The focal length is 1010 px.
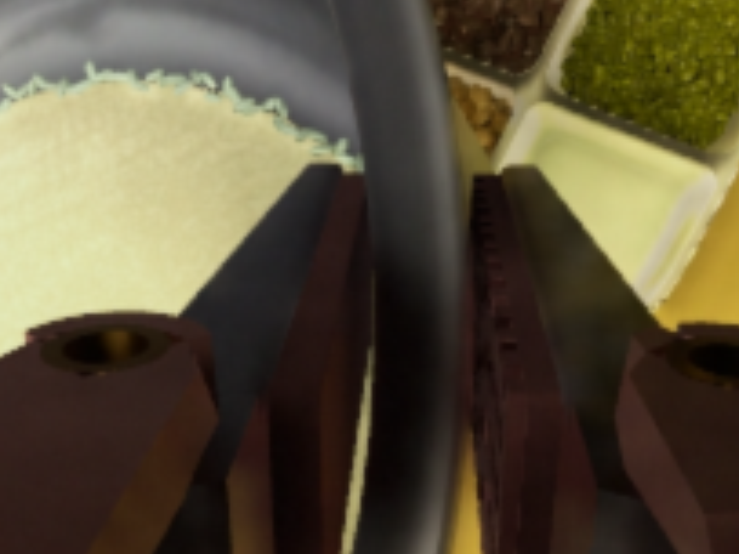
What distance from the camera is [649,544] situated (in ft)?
0.142

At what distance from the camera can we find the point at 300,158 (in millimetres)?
208

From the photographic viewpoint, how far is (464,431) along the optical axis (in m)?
0.080

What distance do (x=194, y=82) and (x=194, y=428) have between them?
18.3 cm

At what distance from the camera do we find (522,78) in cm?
39.2

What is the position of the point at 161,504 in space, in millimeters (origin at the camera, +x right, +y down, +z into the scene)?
(-8, 9, 39)

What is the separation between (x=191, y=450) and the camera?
0.143 feet

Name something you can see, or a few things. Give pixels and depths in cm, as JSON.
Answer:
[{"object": "white divided dish", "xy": [649, 198], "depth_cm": 38.9}]

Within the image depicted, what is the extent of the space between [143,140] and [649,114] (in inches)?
9.04

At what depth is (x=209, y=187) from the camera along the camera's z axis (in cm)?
20.9

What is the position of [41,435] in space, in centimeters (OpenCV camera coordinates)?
(-1.3, 0.6, 3.8)

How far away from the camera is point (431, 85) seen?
84 mm

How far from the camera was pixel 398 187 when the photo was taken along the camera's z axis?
0.083 meters
